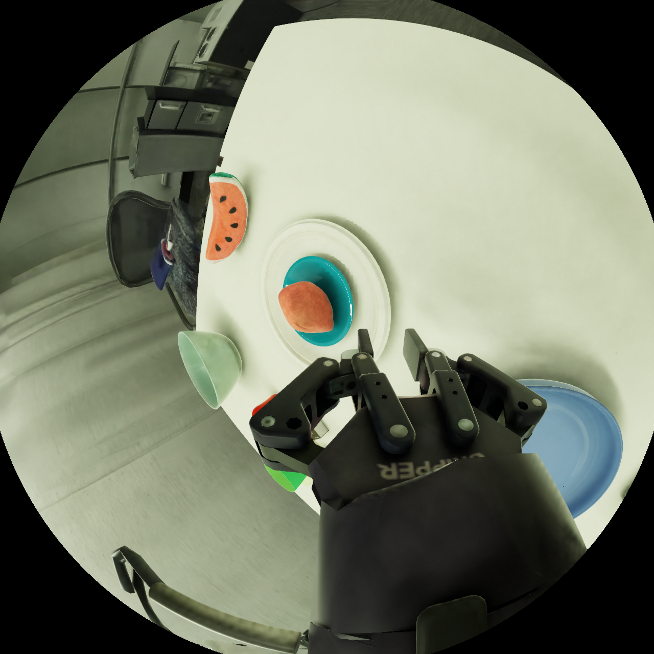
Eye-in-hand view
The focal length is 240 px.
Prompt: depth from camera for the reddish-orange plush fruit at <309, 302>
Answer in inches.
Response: I'd say 8.3 in.

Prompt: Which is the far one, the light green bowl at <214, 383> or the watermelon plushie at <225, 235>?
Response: The light green bowl is deeper.

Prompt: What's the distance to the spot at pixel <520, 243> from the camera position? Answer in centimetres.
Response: 12.3 cm, roughly.

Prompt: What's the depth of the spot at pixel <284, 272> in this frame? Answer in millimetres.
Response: 280 mm.

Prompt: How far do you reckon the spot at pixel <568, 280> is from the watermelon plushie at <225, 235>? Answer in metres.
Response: It's about 0.369 m.

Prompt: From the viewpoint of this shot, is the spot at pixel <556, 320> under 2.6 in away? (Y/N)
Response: N.

